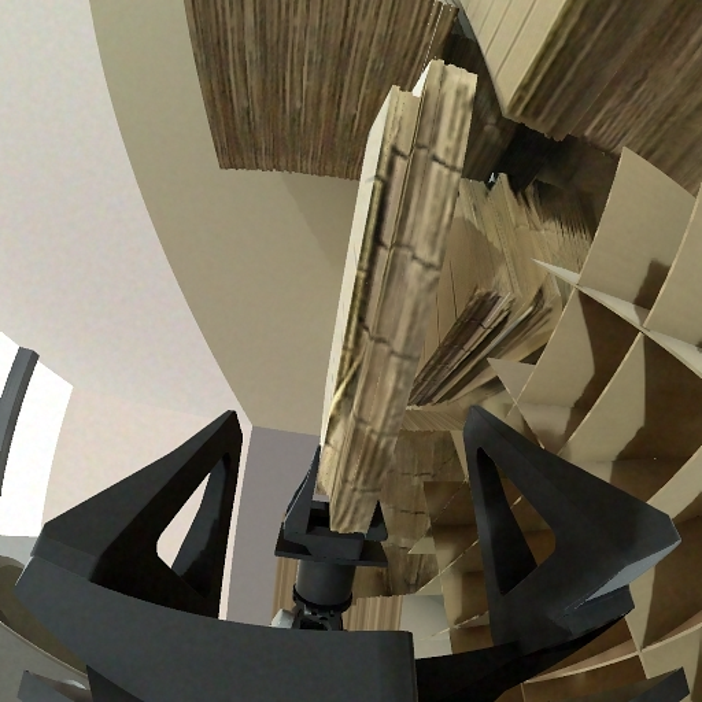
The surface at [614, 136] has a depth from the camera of 19.1cm.
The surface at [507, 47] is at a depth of 18.5cm.
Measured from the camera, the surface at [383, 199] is 18.2cm away.
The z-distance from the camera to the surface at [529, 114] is 19.9cm.
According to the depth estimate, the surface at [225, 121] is 42.8cm from the camera.
